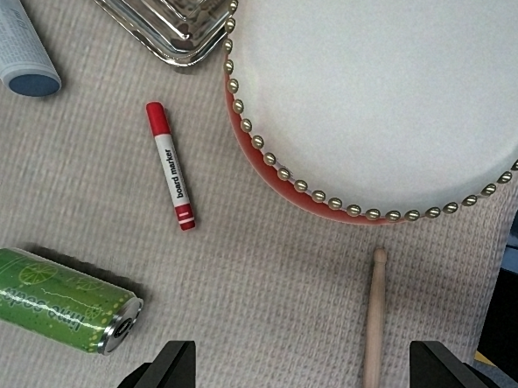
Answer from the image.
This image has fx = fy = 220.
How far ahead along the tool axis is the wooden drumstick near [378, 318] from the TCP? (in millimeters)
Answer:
Roughly 177mm
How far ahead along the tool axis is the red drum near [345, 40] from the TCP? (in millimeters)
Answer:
Roughly 64mm
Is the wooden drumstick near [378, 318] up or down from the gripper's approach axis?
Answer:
Down
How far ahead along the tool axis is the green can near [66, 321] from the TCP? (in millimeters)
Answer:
Roughly 132mm
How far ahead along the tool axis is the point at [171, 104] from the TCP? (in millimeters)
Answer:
Roughly 190mm
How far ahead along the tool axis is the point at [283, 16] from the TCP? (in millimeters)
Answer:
Roughly 63mm
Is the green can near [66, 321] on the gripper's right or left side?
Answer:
Left
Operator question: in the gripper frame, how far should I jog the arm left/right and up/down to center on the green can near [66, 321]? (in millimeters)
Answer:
Left 196mm, then down 63mm
